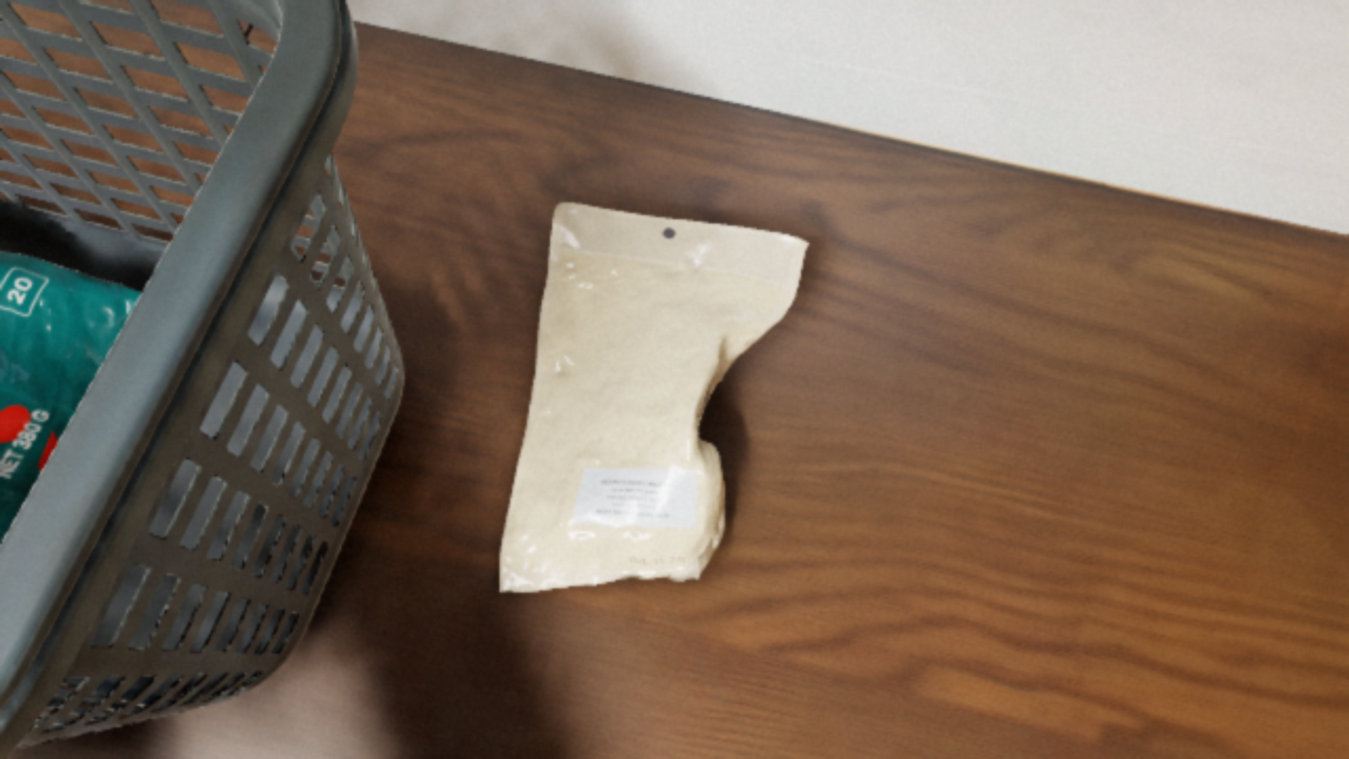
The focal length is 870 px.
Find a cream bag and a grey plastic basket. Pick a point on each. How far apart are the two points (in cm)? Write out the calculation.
Cream bag: at (582, 479), depth ≈ 47.0 cm
Grey plastic basket: at (235, 443), depth ≈ 47.5 cm
Offset in the image plane ≈ 19.2 cm
Depth offset = 47.5 − 47.0 = 0.5 cm
Total distance = √(offset in the image plane² + depth offset²) = √(19.2² + 0.5²) = 19.2 cm
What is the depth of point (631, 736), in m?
0.45
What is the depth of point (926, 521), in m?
0.50
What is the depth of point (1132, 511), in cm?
50.1
